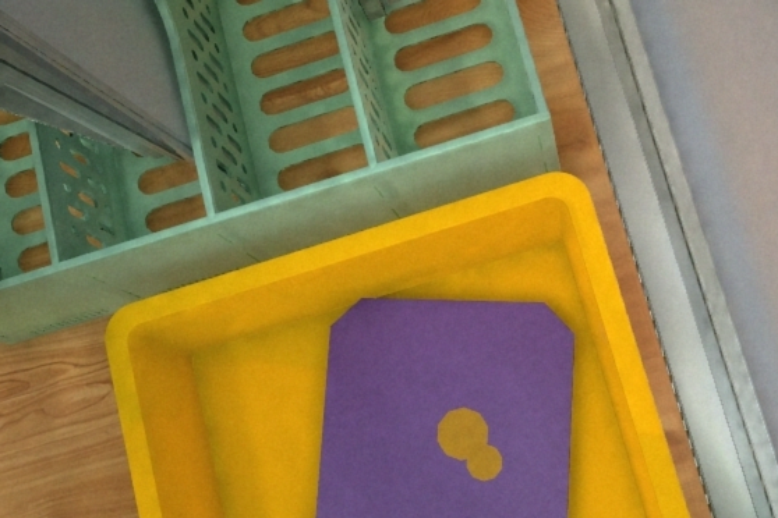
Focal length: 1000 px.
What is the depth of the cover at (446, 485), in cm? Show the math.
Actual size ≈ 13.0 cm
Endpoints: (318, 480), (568, 490)
Size in the image = √((568 − 318)² + (490 − 480)²) = 250 px
Depth = focal length × actual size / size in the image = 1000 × 13.0 / 250 = 52.0 cm
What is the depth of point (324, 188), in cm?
46.7
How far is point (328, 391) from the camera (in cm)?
53.2
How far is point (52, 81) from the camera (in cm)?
43.8
